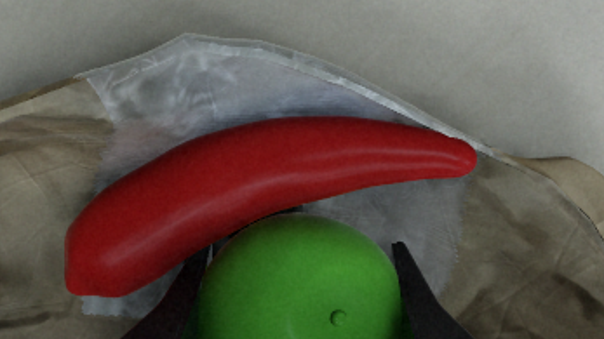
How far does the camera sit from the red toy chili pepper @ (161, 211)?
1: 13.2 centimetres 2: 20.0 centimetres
2
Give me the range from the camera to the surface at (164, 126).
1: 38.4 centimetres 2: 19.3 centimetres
2
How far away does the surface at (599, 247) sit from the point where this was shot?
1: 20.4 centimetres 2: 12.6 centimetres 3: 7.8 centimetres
1
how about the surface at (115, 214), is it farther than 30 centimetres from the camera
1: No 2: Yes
1
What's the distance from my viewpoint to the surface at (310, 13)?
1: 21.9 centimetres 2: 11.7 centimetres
1
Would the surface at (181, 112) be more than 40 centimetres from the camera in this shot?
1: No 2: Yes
1
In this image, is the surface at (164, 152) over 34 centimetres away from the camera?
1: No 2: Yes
1
